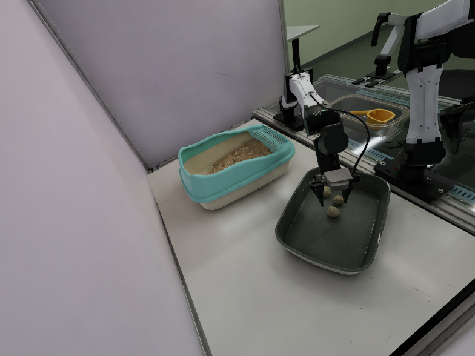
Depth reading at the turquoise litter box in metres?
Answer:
1.05
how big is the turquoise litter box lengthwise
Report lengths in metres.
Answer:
0.45
